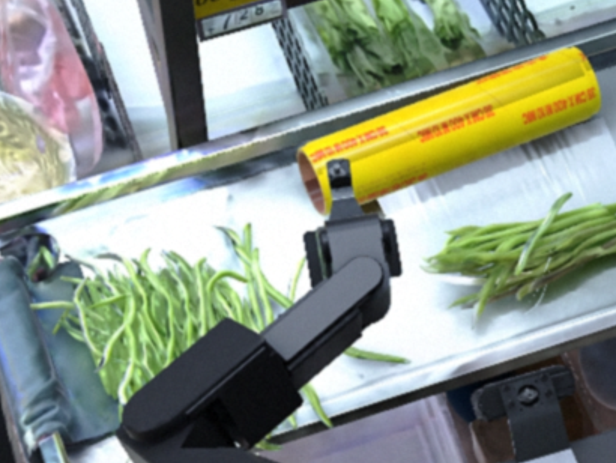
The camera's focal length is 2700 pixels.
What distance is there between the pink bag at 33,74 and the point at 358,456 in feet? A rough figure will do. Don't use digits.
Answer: two feet
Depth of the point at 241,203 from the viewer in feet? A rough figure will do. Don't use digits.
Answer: eleven feet
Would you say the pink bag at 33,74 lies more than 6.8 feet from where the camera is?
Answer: yes
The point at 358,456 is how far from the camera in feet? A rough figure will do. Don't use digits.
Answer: eleven feet
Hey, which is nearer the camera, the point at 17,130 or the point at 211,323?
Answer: the point at 211,323
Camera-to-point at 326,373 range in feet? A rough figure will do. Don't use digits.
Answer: ten feet
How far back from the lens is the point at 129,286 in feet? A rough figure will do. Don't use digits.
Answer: ten feet
